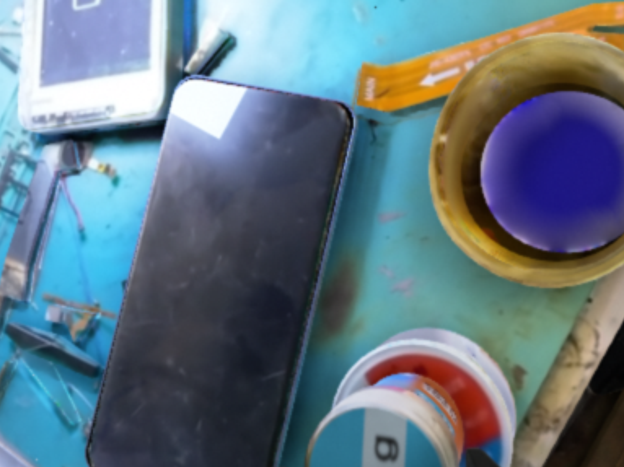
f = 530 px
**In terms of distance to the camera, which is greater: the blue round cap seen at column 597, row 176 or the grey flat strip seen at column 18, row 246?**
The grey flat strip

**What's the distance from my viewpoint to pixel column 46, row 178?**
25.2 centimetres

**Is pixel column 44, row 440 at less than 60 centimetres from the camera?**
Yes

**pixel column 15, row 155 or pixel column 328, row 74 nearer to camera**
Pixel column 328, row 74

